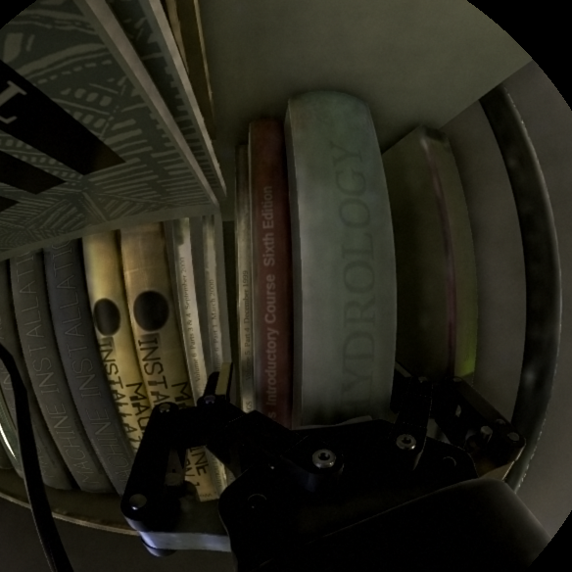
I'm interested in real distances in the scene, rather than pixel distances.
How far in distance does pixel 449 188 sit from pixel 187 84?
0.432 ft

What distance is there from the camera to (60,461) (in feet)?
0.382

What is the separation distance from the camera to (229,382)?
4.52 inches

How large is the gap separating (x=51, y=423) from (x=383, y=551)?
22.3 cm

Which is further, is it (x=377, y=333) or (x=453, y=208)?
(x=453, y=208)

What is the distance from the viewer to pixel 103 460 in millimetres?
126

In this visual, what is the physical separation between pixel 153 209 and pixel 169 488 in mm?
99

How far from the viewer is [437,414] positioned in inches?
4.11

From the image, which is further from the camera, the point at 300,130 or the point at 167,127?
the point at 300,130

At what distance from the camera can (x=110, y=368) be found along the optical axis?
0.436 ft

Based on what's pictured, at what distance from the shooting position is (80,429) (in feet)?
0.409

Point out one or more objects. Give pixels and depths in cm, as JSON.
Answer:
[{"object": "grey volume", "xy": [45, 338], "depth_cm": 12.1}, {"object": "thin journal", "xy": [214, 291], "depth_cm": 14.6}, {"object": "tall red book", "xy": [271, 298], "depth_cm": 11.6}]

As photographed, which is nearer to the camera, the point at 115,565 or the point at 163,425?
the point at 163,425

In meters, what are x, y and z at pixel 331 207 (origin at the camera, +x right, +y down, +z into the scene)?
(0.018, -0.030, 0.096)

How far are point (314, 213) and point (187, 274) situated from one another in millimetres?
82

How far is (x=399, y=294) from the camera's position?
160mm

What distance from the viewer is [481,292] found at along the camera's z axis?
11.8cm

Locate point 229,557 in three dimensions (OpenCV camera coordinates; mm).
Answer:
(-44, 268, 151)
